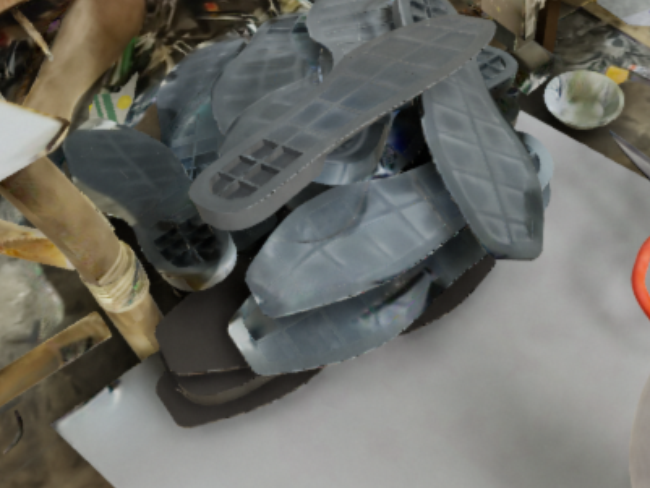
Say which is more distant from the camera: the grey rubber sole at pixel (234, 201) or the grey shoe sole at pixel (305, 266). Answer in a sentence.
It's the grey shoe sole.
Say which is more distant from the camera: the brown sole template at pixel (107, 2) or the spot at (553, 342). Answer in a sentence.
It's the brown sole template at pixel (107, 2).
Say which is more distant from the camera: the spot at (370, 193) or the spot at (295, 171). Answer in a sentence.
It's the spot at (370, 193).
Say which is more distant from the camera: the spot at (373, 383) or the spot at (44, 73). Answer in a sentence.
It's the spot at (44, 73).
